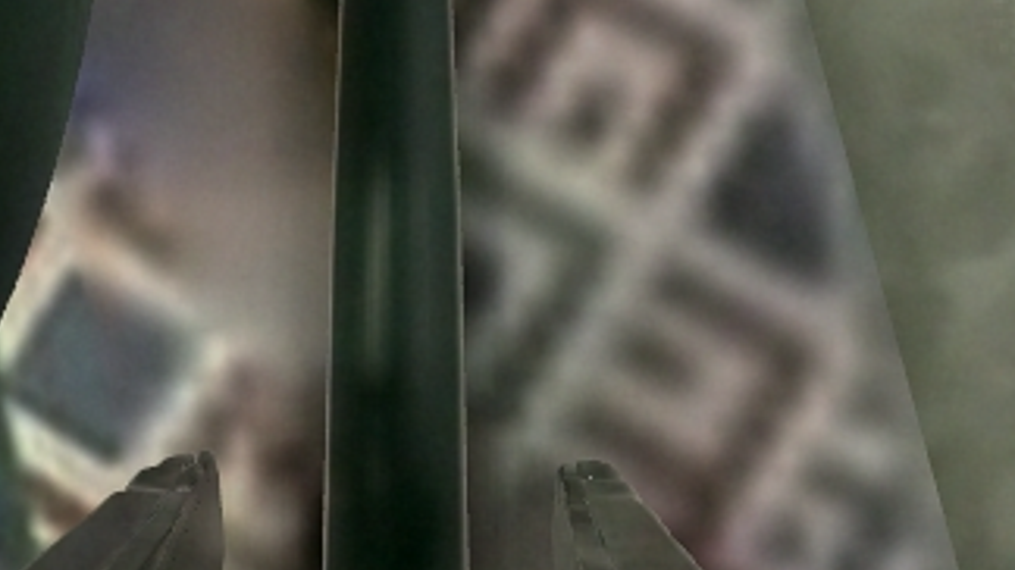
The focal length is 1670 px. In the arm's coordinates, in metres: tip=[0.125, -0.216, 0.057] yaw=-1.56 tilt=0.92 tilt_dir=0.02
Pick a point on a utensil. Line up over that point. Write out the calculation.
Utensil: pixel (399, 248)
Spot straight below the gripper: (398, 449)
Gap right in the picture ≈ 0.000 m
Gap up in the picture ≈ 0.018 m
Picture right, in the arm's axes = (cos(yaw), sin(yaw)) = (cos(-1.56), sin(-1.56)) = (0.011, -1.000)
Picture up, in the arm's axes = (-sin(yaw), cos(yaw)) = (1.000, 0.011)
Move = gap right * picture right + gap up * picture up = 0.000 * (0.011, -1.000) + 0.018 * (1.000, 0.011) = (0.018, 0.000) m
Goal = tip + move = (0.125, -0.216) + (0.018, 0.000) = (0.143, -0.216) m
Length of the move = sqrt(0.018^2 + 0.000^2) = 0.018 m
Lined up to begin with (within 0.02 m)? 0.018 < 0.02, so yes
